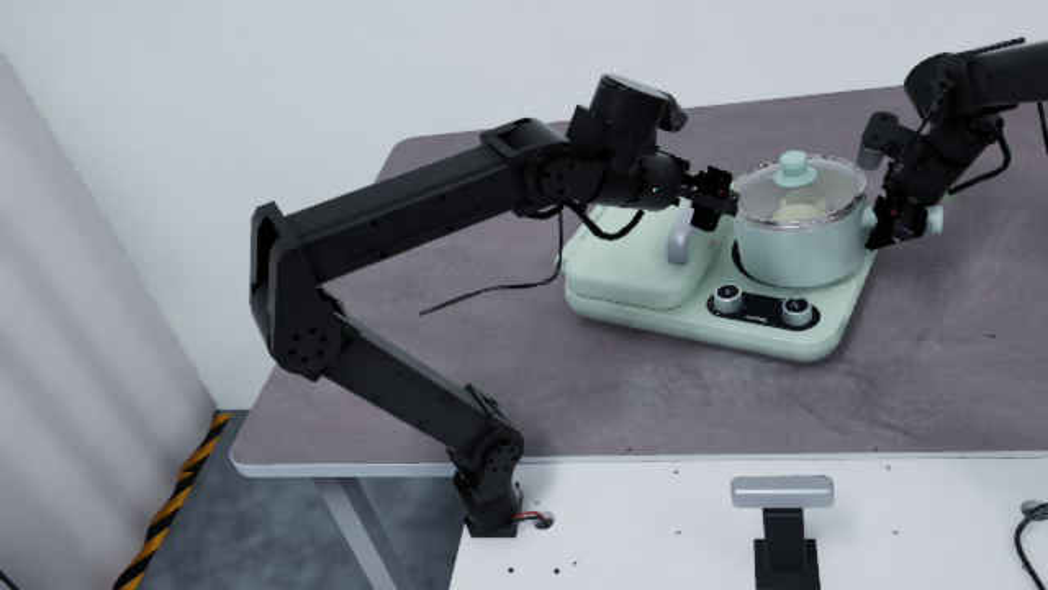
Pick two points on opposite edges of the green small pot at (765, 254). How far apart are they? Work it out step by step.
True span ≈ 14.9 cm
Edge pixels: (740, 256), (867, 233)
Apparent span = √((867 − 740)² + (256 − 233)²) = 129 px
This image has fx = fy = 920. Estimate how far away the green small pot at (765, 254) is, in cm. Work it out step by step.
Depth = focal length × true span / apparent span = 920 × 14.9 / 129 = 106.3 cm
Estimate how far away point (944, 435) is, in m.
0.969
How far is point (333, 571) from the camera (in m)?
1.958
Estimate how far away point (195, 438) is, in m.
2.290
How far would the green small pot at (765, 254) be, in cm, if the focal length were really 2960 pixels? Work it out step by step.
Depth = focal length × true span / apparent span = 2960 × 14.9 / 129 = 341.9 cm
